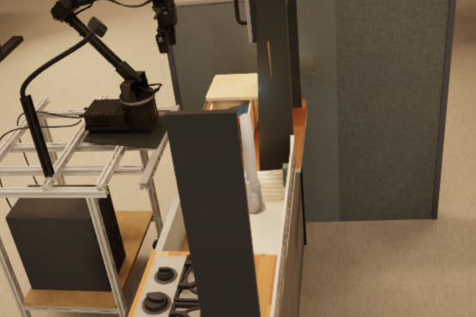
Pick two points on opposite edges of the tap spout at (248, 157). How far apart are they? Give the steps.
Physical size ≈ 16.4 cm
Edges: (244, 113), (252, 185)
Size in the image = √((252 - 244)² + (185 - 113)²) = 72 px
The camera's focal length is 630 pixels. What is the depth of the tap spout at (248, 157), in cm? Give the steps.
Distance = focal length × physical size / size in the image = 630 × 16.4 / 72 = 143.5 cm
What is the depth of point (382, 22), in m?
1.825
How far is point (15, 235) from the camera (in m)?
1.755
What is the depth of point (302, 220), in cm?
205.9
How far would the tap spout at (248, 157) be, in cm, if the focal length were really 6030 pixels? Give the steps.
Distance = focal length × physical size / size in the image = 6030 × 16.4 / 72 = 1373.5 cm
